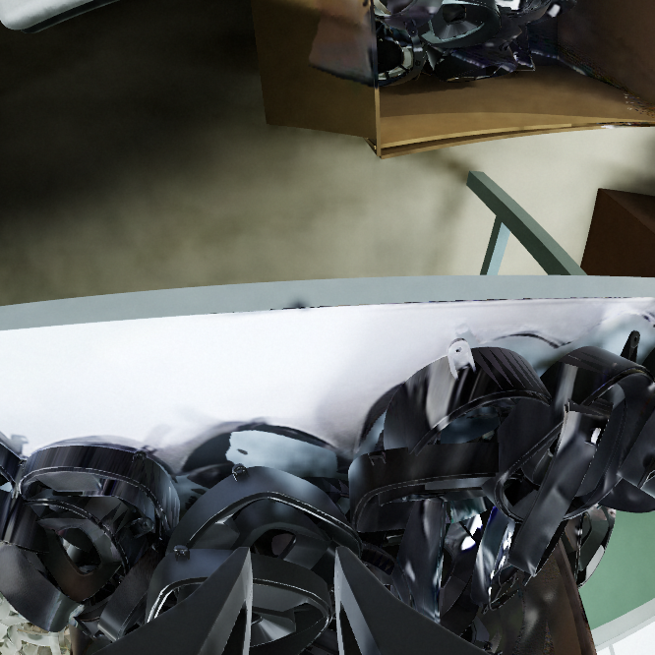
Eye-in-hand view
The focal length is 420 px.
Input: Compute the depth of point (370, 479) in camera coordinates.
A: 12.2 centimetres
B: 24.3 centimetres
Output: B
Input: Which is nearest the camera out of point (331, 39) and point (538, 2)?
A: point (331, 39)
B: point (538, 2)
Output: A
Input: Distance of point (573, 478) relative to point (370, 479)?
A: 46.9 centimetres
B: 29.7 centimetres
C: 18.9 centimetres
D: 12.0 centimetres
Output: D
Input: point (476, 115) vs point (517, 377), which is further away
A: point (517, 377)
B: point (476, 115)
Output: B
